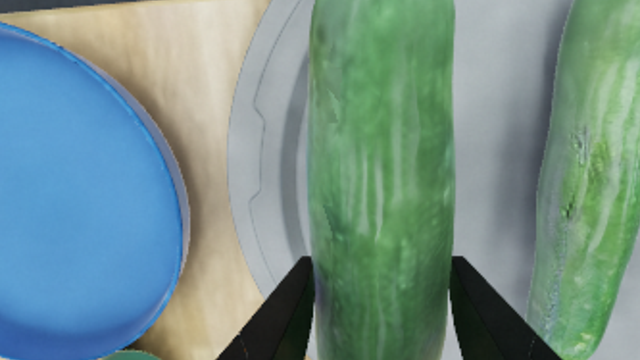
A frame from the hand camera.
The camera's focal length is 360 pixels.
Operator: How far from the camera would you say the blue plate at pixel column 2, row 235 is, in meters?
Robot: ~0.24 meters
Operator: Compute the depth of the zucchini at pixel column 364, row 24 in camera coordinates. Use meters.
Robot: ~0.08 meters
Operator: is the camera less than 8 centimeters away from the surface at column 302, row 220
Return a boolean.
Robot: false
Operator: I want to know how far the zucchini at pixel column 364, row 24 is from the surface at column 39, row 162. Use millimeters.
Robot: ~212 millimeters
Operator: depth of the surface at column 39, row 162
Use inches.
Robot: ~9 inches
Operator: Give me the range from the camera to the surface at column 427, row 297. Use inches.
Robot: ~4 inches
